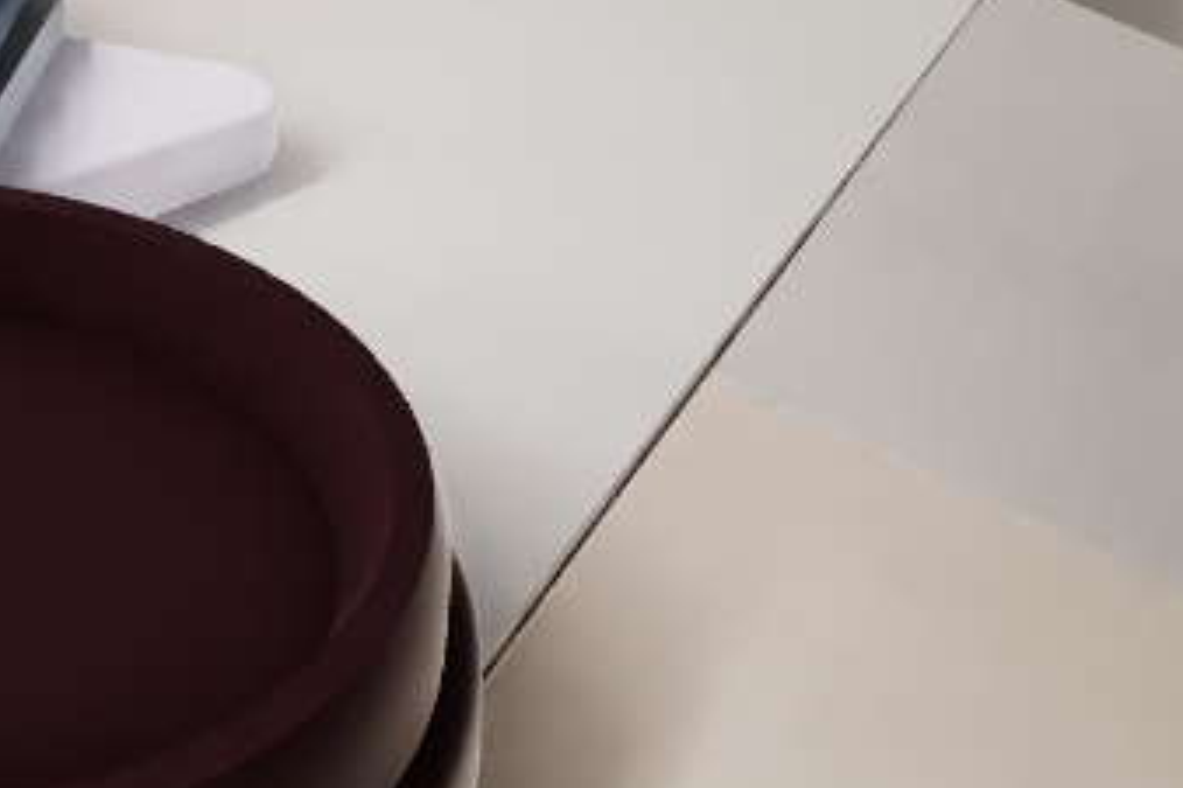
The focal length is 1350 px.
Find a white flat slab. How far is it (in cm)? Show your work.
Pixel: (89, 117)
Edges: (21, 105), (272, 159)
Span in pixels = sqrt((272 - 21)^2 + (159 - 105)^2) = 257 px
True span ≈ 3.2 cm
Distance from the camera = focal length * true span / span in pixels = 1350 * 3.2 / 257 = 16.8 cm
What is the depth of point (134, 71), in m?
0.179
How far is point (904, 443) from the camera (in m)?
0.187
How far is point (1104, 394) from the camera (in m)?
0.217
